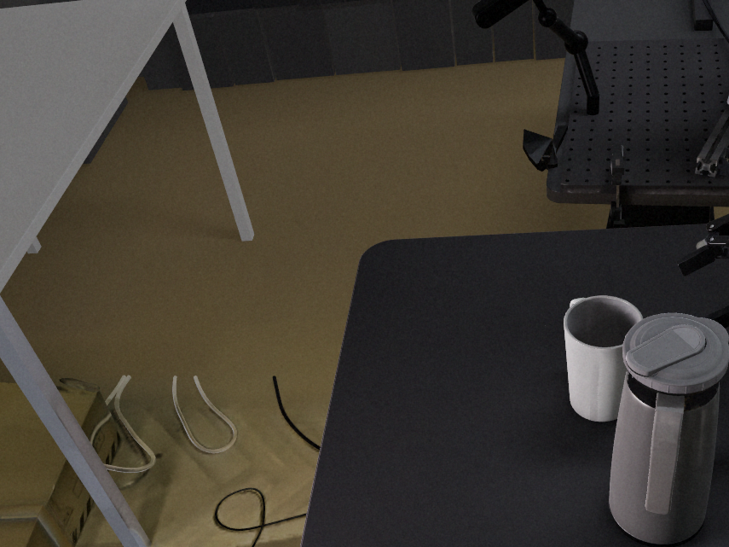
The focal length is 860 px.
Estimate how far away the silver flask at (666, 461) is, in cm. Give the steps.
Actual size ≈ 9.1 cm
Endpoints: (612, 454), (712, 467)
Size in pixels = sqrt((712 - 612)^2 + (467 - 454)^2) = 101 px
Distance = focal length * actual size / size in pixels = 860 * 9.1 / 101 = 77.5 cm
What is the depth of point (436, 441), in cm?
99.1
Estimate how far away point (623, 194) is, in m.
1.32
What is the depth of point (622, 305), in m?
0.94
